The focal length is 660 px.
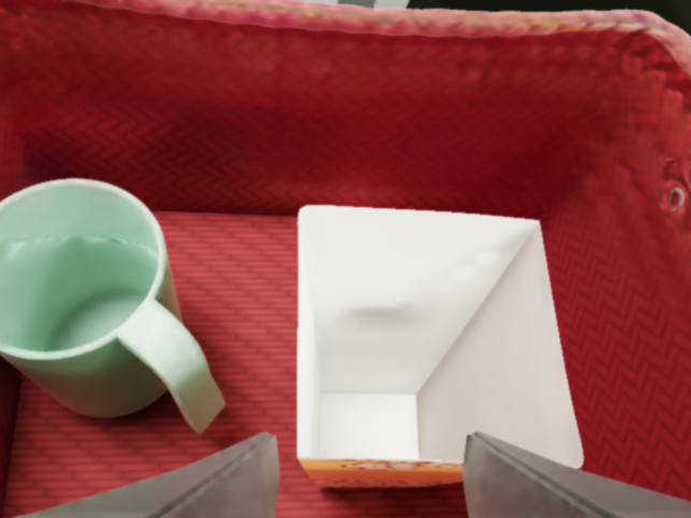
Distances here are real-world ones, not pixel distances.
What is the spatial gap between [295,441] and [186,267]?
0.129 metres

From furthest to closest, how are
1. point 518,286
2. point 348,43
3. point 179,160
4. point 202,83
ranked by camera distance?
point 179,160 → point 202,83 → point 348,43 → point 518,286

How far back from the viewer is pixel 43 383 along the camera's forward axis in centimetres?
30.5

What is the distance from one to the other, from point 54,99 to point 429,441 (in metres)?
0.272

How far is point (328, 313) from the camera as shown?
12.17 inches

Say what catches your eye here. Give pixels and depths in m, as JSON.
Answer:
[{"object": "green mug", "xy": [91, 245], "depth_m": 0.350}]

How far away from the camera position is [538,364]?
242 mm

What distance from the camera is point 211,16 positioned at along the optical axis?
0.304 m

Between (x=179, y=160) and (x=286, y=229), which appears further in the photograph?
(x=286, y=229)

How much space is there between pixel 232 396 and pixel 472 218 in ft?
0.645

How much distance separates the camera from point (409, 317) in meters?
0.314

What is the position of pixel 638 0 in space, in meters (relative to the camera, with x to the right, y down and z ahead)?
(0.384, -0.339, 0.857)

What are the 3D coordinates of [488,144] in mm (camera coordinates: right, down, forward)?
(84, -68, 387)

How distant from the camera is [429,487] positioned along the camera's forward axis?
0.368 metres

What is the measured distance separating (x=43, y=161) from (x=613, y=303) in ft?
1.113

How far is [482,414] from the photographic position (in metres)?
0.288

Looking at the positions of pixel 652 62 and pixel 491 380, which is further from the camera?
pixel 652 62

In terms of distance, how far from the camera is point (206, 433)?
0.370 metres
